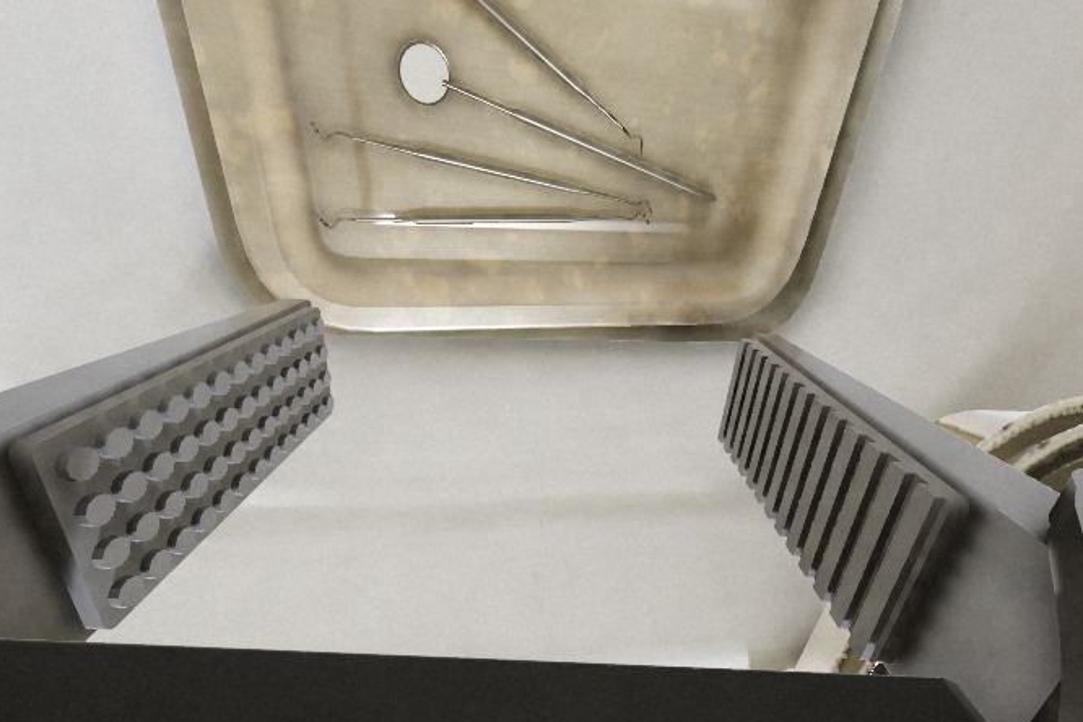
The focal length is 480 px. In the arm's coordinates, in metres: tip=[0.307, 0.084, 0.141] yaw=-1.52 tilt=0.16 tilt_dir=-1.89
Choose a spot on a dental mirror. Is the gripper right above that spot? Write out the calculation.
Dental mirror: pixel (430, 70)
Spot straight below the gripper: (503, 243)
Error right in the picture ≈ -0.030 m
Error up in the picture ≈ 0.065 m
Picture right, in the arm's axes = (cos(yaw), sin(yaw)) = (cos(-1.52), sin(-1.52)) = (0.051, -0.999)
Picture up, in the arm's axes = (-sin(yaw), cos(yaw)) = (0.999, 0.051)
Move = error right × picture right + error up × picture up = -0.030 × (0.051, -0.999) + 0.065 × (0.999, 0.051) = (0.063, 0.033) m
Target = tip + move = (0.307, 0.084) + (0.063, 0.033) = (0.370, 0.117) m
Distance to move = √(0.063² + 0.033²) = 0.071 m
Lined up (within 0.02 m)? 0.071 ≥ 0.02, so no
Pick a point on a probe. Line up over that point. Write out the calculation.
Probe: pixel (509, 217)
Spot straight below the gripper: (503, 243)
Error right in the picture ≈ 0.003 m
Error up in the picture ≈ 0.013 m
Picture right, in the arm's axes = (cos(yaw), sin(yaw)) = (cos(-1.52), sin(-1.52)) = (0.051, -0.999)
Picture up, in the arm's axes = (-sin(yaw), cos(yaw)) = (0.999, 0.051)
Move = error right × picture right + error up × picture up = 0.003 × (0.051, -0.999) + 0.013 × (0.999, 0.051) = (0.013, -0.002) m
Target = tip + move = (0.307, 0.084) + (0.013, -0.002) = (0.320, 0.082) m
Distance to move = √(0.013² + (-0.002)²) = 0.013 m
Lined up before the move (within 0.02 m)? 0.013 < 0.02, so yes
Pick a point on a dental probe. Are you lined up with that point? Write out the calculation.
Dental probe: pixel (537, 51)
Spot straight below the gripper: (503, 243)
Error right in the picture ≈ 0.012 m
Error up in the picture ≈ 0.075 m
Picture right, in the arm's axes = (cos(yaw), sin(yaw)) = (cos(-1.52), sin(-1.52)) = (0.051, -0.999)
Picture up, in the arm's axes = (-sin(yaw), cos(yaw)) = (0.999, 0.051)
Move = error right × picture right + error up × picture up = 0.012 × (0.051, -0.999) + 0.075 × (0.999, 0.051) = (0.076, -0.008) m
Target = tip + move = (0.307, 0.084) + (0.076, -0.008) = (0.383, 0.076) m
Distance to move = √(0.076² + (-0.008)²) = 0.076 m
Lined up (within 0.02 m)? 0.076 ≥ 0.02, so no
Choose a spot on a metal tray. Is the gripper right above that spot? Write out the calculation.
Metal tray: pixel (734, 104)
Spot straight below the gripper: (503, 243)
Error right in the picture ≈ 0.108 m
Error up in the picture ≈ 0.067 m
Picture right, in the arm's axes = (cos(yaw), sin(yaw)) = (cos(-1.52), sin(-1.52)) = (0.051, -0.999)
Picture up, in the arm's axes = (-sin(yaw), cos(yaw)) = (0.999, 0.051)
Move = error right × picture right + error up × picture up = 0.108 × (0.051, -0.999) + 0.067 × (0.999, 0.051) = (0.072, -0.104) m
Target = tip + move = (0.307, 0.084) + (0.072, -0.104) = (0.379, -0.020) m
Distance to move = √(0.072² + (-0.104)²) = 0.126 m
Lined up (within 0.02 m)? 0.126 ≥ 0.02, so no
